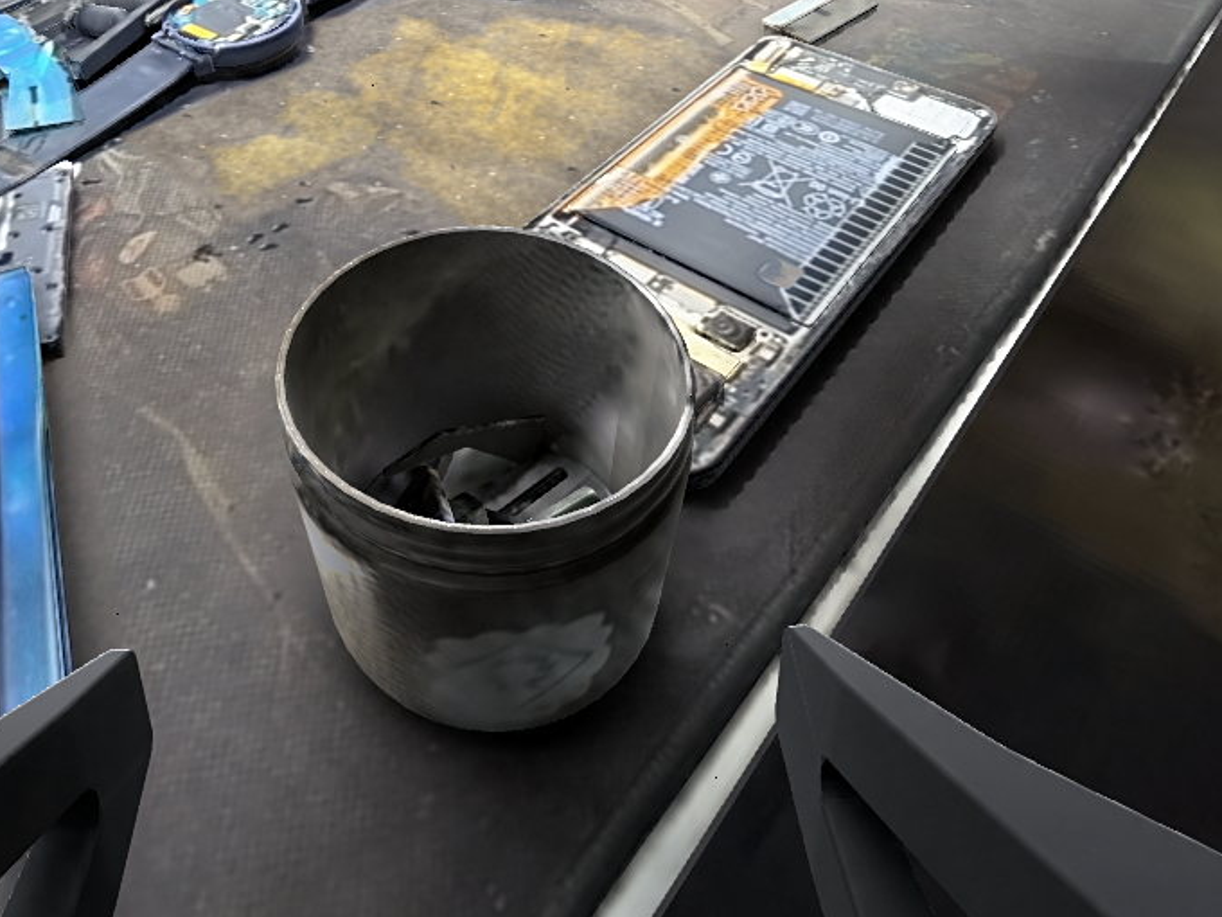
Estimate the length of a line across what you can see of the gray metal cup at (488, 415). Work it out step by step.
Actual size ≈ 7.8 cm
Opposite edges: (465, 226), (528, 727)
Size in pixels = √((528 − 465)² + (727 − 226)²) = 505 px
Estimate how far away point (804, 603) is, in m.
0.17
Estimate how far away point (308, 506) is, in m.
0.13
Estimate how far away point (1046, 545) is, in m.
1.24
